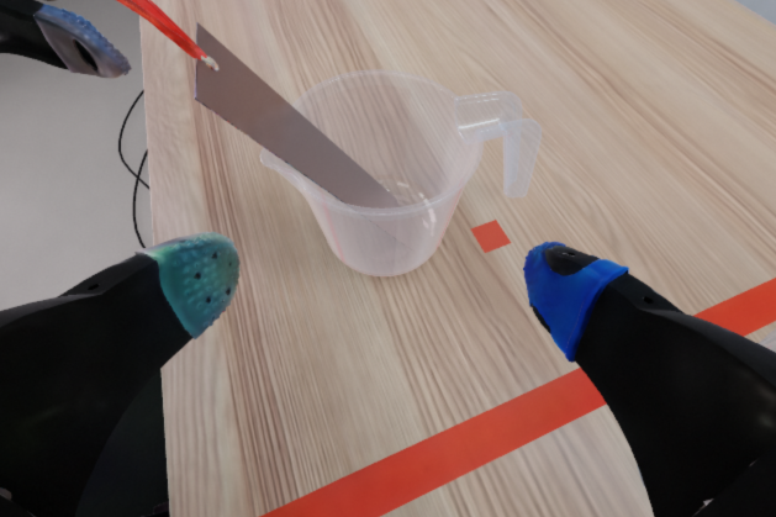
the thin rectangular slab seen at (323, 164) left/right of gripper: left
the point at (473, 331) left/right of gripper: right
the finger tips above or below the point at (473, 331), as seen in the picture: above
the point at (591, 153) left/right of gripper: right
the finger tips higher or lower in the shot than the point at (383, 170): lower
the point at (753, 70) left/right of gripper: right
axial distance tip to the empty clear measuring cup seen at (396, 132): 11 cm
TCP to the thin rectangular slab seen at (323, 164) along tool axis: 5 cm
